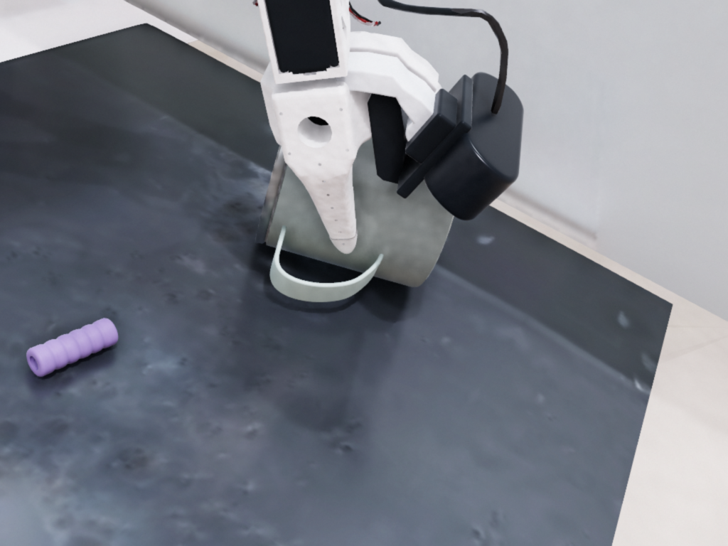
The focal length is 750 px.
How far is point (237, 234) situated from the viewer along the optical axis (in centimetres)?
42.8

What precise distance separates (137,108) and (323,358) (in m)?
0.24

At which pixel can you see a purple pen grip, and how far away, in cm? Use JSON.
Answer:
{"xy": [63, 355], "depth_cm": 31.1}

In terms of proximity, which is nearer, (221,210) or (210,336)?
(210,336)

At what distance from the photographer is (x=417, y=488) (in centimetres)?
32.7

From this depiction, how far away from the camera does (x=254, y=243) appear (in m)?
0.43

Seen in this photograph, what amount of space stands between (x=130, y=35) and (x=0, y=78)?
130 mm

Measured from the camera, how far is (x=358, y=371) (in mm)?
372

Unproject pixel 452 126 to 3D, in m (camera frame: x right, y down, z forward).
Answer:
(0.037, -0.060, 0.308)

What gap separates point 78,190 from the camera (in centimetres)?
41.5

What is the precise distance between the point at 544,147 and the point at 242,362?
284mm

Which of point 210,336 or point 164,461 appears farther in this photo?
point 210,336

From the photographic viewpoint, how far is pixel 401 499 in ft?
1.05

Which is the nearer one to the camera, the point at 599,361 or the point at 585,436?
the point at 585,436

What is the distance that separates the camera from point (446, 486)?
0.33 meters

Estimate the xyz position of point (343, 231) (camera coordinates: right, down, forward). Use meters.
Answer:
(-0.010, -0.020, 0.366)

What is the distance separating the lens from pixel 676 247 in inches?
20.22

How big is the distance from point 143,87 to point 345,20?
263mm
